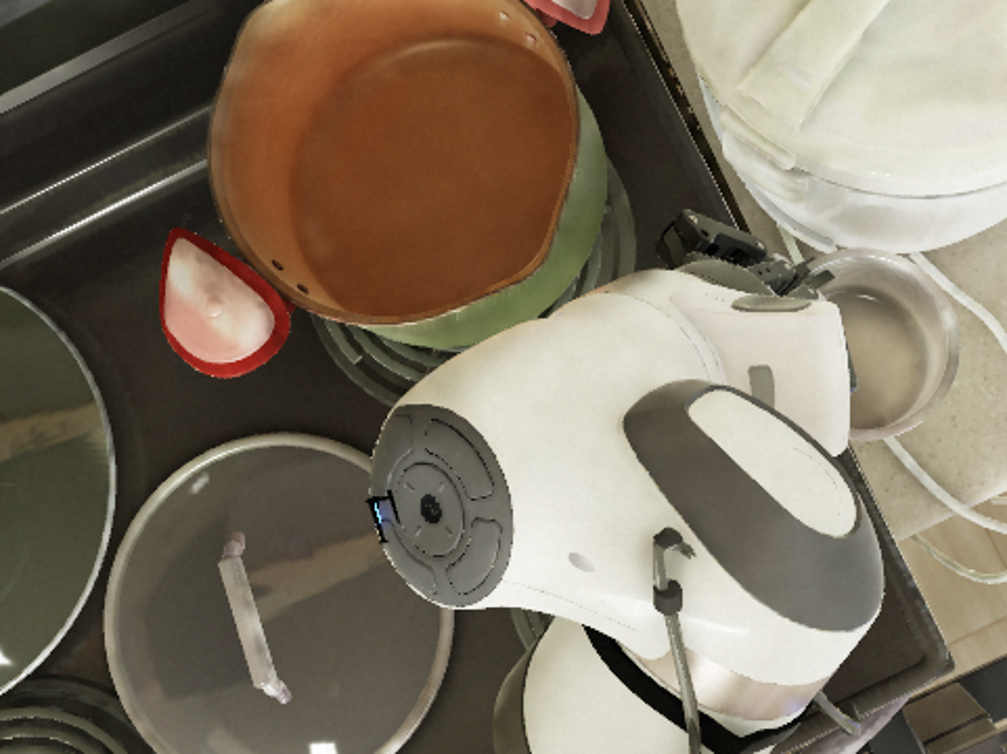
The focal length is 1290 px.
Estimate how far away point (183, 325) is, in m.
0.726
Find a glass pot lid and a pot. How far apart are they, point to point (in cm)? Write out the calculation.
Glass pot lid: pixel (248, 660), depth ≈ 81.1 cm
Pot: pixel (375, 191), depth ≈ 88.1 cm
Offset across the image ≈ 30.9 cm
Depth offset = 88.1 − 81.1 = 7.0 cm
Total distance = √(offset across the image² + depth offset²) = √(30.9² + 7.0²) = 31.7 cm
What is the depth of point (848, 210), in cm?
74.9
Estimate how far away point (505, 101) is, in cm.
88.1
